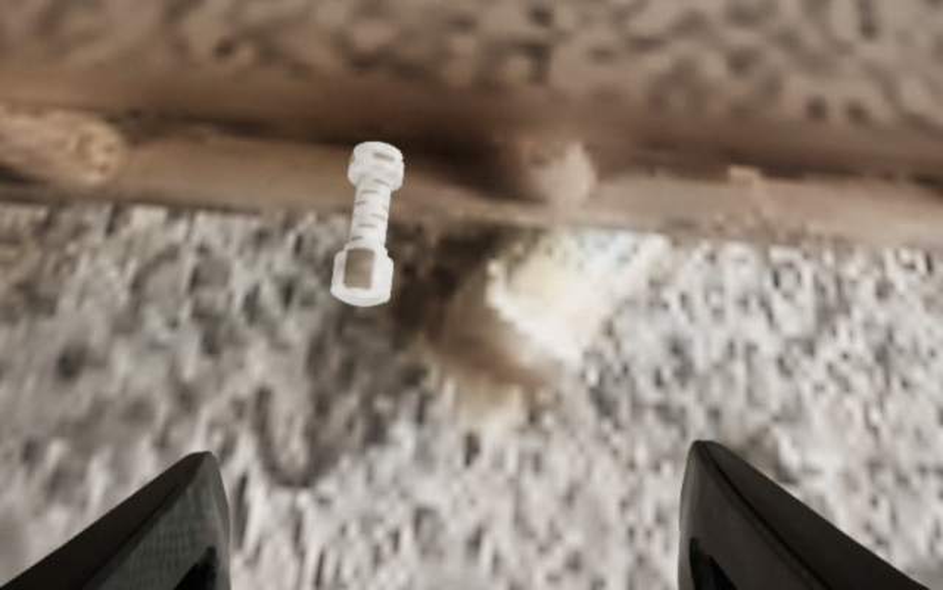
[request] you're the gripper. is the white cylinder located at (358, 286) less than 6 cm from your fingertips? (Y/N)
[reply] N.
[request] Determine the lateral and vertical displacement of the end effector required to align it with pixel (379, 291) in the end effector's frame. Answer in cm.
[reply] 2.3 cm to the left; 4.5 cm down.
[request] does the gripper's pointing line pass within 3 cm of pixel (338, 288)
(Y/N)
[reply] N.
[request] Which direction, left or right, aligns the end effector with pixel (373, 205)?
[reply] Left.
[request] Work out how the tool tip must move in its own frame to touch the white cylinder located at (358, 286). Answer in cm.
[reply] 2.9 cm to the left; 4.2 cm down; 12.8 cm forward.
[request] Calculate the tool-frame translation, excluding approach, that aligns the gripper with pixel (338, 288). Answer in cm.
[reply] 3.5 cm to the left; 4.4 cm down.
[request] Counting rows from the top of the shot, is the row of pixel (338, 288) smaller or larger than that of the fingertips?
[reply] Smaller.
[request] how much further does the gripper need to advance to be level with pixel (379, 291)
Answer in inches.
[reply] Approximately 5.1 in.
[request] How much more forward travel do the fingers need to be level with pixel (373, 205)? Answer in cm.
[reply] Approximately 15.3 cm.
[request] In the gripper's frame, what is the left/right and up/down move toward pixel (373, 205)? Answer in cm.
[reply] 2.5 cm to the left; 2.6 cm down.
